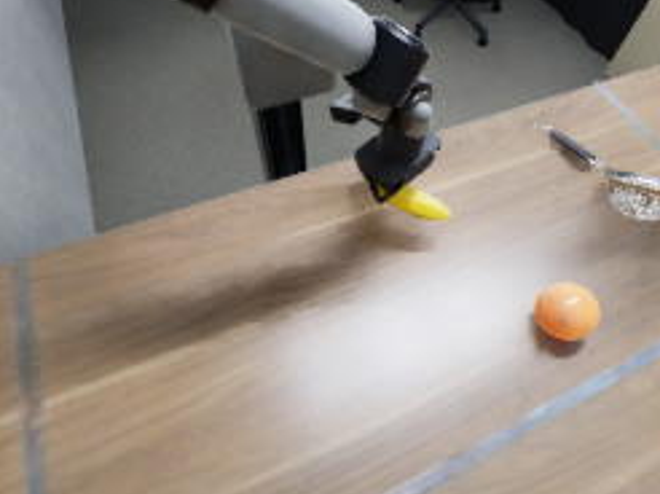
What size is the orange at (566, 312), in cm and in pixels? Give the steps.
True size ≈ 7.1 cm
Edge pixels: (558, 338), (575, 284)
Size in pixels = √((575 − 558)² + (338 − 284)²) = 57 px
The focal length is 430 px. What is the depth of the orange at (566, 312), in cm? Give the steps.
Depth = focal length × true size / size in pixels = 430 × 7.1 / 57 = 53.6 cm
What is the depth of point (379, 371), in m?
0.539
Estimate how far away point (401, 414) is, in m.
0.514
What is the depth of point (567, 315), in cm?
52.3
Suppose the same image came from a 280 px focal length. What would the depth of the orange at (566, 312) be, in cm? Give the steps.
Depth = focal length × true size / size in pixels = 280 × 7.1 / 57 = 34.9 cm
